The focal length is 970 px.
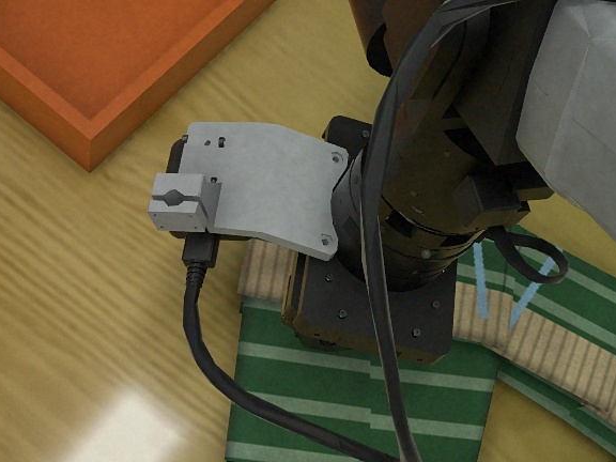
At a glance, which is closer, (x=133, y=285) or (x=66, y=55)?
(x=133, y=285)

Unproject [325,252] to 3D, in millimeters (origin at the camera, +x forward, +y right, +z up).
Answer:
(388, 7, -9)

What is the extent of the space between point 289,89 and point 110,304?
0.170 metres

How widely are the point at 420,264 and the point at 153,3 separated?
0.928ft

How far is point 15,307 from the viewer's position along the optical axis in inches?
19.34

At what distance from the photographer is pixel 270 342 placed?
0.503 m

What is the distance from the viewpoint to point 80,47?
0.552 metres

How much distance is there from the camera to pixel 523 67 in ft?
0.793

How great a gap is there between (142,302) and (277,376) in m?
0.081

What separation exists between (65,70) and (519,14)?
360mm

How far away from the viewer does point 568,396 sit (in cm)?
52.4

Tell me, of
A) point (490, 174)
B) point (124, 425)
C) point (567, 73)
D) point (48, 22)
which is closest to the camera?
point (567, 73)

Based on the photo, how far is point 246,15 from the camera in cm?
56.9

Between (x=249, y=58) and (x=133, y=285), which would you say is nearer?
(x=133, y=285)

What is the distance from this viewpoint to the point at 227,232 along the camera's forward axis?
0.391 m

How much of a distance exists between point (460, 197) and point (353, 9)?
0.091m

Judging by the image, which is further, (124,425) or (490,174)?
(124,425)

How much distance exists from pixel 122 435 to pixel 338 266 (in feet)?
0.515

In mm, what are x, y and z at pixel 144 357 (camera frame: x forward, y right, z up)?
(496, -83, -65)

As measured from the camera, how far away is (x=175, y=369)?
1.629ft

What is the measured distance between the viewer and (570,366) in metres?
0.522

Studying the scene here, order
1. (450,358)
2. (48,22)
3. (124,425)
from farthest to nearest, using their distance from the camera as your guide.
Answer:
(48,22), (450,358), (124,425)

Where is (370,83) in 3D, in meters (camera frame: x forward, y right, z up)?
(0.591, 0.038, 0.090)
